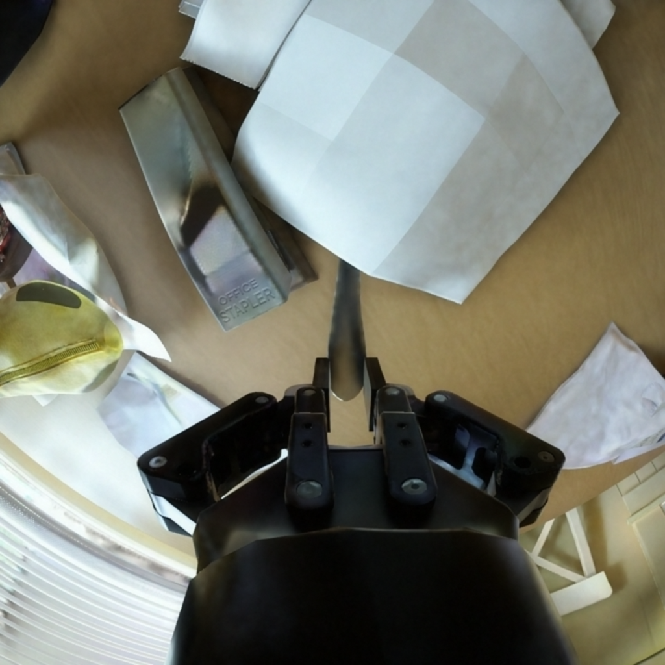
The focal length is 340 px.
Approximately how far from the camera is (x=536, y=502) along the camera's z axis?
0.268 ft

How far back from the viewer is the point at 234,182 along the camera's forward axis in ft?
0.439

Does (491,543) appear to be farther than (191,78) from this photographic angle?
No

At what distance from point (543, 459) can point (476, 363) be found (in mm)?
153

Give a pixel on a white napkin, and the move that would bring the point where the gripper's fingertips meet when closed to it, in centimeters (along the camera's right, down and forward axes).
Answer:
(615, 419), offset (28.3, 6.7, 7.8)

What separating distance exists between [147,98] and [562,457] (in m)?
0.206

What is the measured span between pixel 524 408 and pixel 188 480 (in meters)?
0.276

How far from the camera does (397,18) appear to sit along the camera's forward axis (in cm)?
8.2

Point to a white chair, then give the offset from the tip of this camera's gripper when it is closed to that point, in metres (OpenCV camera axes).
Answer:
(580, 597), offset (0.736, 0.773, 0.414)

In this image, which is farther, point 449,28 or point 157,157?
point 157,157

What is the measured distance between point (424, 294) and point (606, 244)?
5.49 inches

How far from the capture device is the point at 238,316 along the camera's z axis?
0.488 ft

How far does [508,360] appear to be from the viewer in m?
0.228

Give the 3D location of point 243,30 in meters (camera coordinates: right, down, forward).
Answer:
(-0.038, -0.127, 0.098)

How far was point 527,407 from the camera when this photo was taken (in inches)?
10.16

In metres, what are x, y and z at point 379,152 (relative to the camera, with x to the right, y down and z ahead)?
(0.017, -0.067, 0.112)

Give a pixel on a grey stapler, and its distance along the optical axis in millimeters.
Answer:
[236,260], 137 millimeters

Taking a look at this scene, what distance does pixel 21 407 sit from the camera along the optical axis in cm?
27.6

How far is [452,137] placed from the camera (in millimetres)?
106

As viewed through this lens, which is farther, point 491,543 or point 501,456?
point 501,456
